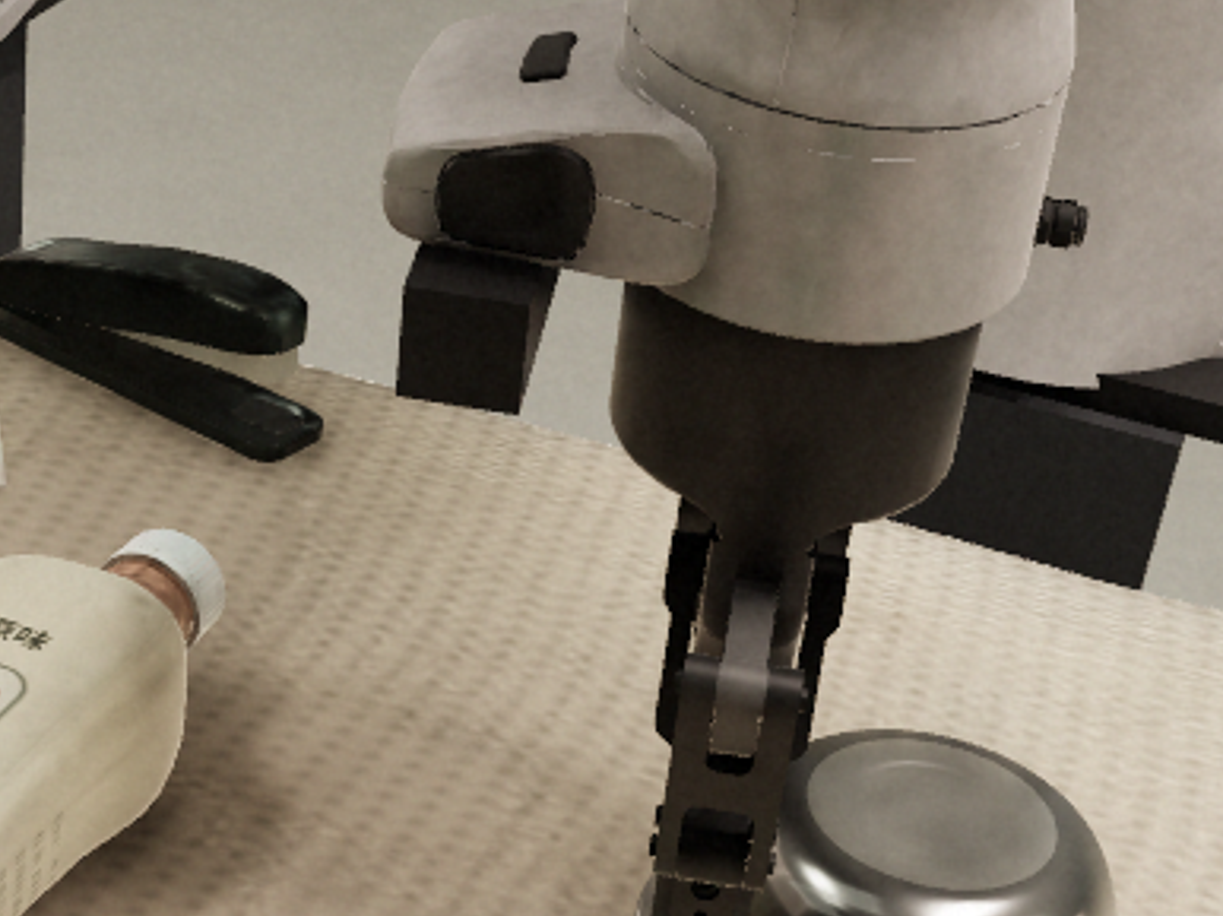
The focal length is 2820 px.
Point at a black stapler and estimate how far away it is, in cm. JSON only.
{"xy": [160, 321], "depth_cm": 85.5}
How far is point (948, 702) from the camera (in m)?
0.796
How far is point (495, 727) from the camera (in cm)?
75.5
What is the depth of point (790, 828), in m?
0.656
